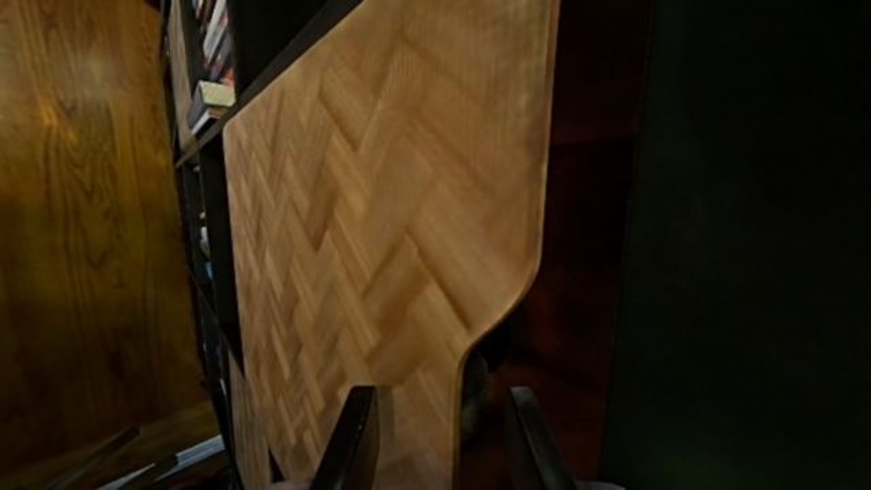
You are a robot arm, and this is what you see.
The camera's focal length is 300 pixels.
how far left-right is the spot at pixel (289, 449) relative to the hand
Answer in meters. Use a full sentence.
Compared with the fingertips, the spot at pixel (289, 449) sits off to the side by 0.106 meters left.
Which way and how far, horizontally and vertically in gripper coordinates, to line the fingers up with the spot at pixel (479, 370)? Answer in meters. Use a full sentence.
Aligning the claw with the spot at pixel (479, 370) in the tool frame takes 0.040 meters right and 0.104 meters down.
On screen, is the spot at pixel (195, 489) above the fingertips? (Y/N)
N.
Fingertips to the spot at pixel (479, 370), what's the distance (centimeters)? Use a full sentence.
The Euclidean distance from the gripper fingertips to the spot at pixel (479, 370) is 21.0 centimeters.
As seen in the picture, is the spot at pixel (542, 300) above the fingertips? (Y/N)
Y.
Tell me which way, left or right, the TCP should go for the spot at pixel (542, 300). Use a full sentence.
In the photo, the spot at pixel (542, 300) is found to the right of the gripper.
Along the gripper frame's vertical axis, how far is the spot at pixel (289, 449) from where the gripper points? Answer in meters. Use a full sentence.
The up/down offset of the spot at pixel (289, 449) from the tool axis, in gripper coordinates, is 0.118 meters down.
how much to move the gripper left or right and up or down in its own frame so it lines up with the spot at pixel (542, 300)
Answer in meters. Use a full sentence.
The alignment correction needed for the spot at pixel (542, 300) in the gripper's frame is 0.149 meters right and 0.087 meters down.
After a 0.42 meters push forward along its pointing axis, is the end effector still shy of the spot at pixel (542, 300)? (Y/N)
N.
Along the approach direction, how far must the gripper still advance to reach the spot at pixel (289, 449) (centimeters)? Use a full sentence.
Depth-wise, along the approach, the spot at pixel (289, 449) lies in front of the fingers by 10.6 centimeters.
